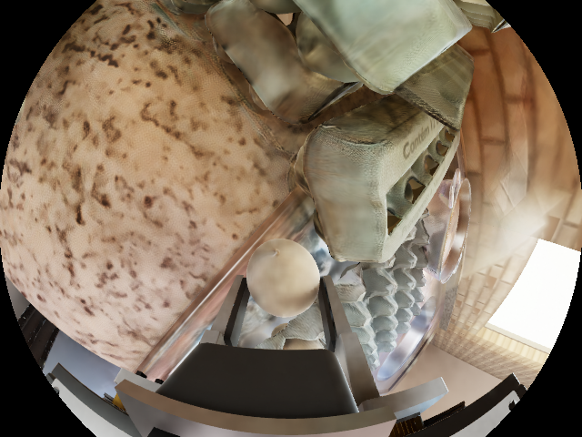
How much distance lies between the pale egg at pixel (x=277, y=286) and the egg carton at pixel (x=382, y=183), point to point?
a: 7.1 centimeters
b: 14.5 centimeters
a: 7.1 centimeters
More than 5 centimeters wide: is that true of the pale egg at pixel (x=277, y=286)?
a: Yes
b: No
b: No
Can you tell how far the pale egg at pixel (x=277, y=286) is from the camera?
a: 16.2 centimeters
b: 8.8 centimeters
b: 8.8 centimeters
